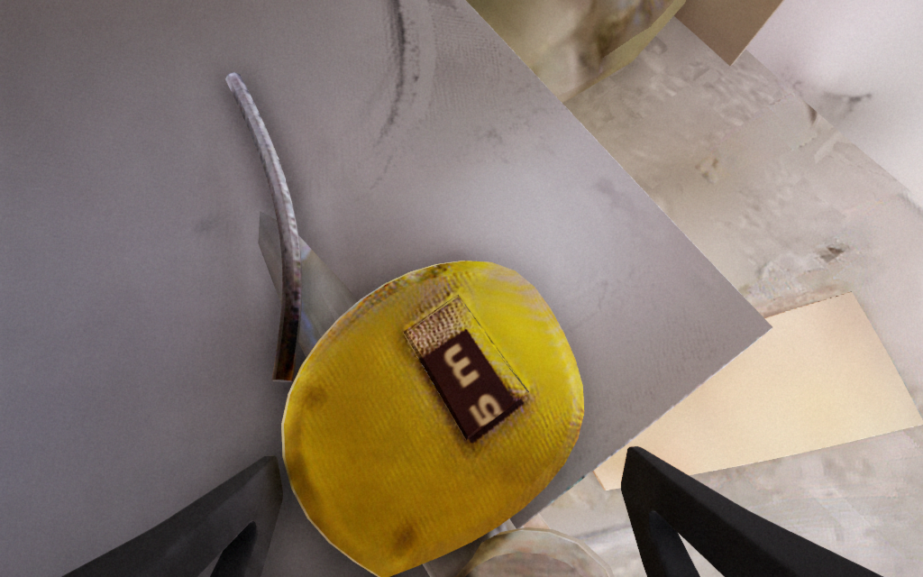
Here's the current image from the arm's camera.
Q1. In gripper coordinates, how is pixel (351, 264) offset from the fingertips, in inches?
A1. Shift 1.4 inches left, 1.5 inches up and 2.4 inches forward.

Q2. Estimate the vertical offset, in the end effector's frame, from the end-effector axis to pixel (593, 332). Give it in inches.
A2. It's 0.4 inches up.

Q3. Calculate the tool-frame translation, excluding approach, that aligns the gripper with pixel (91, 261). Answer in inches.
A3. To center pixel (91, 261) on the tool axis, the gripper moves 4.7 inches left and 1.6 inches up.

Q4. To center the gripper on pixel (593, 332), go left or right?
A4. My answer: right.

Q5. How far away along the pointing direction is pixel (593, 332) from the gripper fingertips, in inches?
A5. It's 2.2 inches.

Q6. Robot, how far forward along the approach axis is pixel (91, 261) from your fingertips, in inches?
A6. Approximately 2.1 inches.

